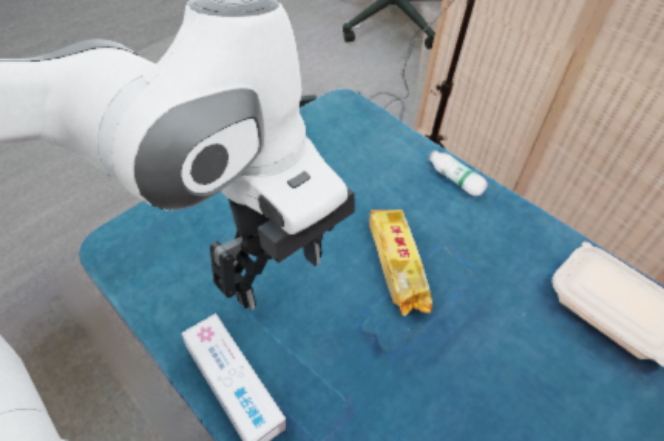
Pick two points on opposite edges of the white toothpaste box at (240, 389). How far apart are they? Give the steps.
True size ≈ 19.7 cm
Edges: (199, 322), (270, 439)
Size in pixels = √((270 - 199)² + (439 - 322)²) = 137 px
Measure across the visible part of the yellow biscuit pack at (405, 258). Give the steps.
True size ≈ 6.4 cm
Edges: (382, 266), (419, 255)
Size in pixels = √((419 - 382)² + (266 - 255)²) = 39 px
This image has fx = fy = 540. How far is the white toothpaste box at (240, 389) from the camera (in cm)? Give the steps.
Depth = focal length × true size / size in pixels = 540 × 19.7 / 137 = 77.6 cm
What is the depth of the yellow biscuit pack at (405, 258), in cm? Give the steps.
Depth = focal length × true size / size in pixels = 540 × 6.4 / 39 = 88.6 cm
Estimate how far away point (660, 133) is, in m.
1.23
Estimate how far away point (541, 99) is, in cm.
156.5
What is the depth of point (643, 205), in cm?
131.9
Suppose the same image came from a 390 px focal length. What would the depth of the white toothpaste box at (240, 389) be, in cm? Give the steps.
Depth = focal length × true size / size in pixels = 390 × 19.7 / 137 = 56.1 cm
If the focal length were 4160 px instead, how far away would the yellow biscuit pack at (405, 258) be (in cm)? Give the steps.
Depth = focal length × true size / size in pixels = 4160 × 6.4 / 39 = 682.7 cm
